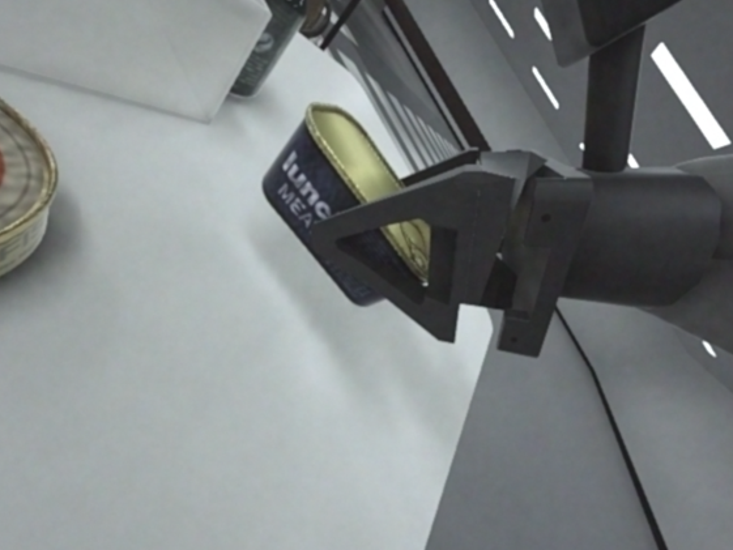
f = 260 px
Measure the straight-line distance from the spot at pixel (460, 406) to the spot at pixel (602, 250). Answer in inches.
9.7 inches.
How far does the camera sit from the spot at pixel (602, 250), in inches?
3.5 inches.
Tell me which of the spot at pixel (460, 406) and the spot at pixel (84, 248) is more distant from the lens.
The spot at pixel (460, 406).
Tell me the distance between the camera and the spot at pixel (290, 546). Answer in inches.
4.9 inches.
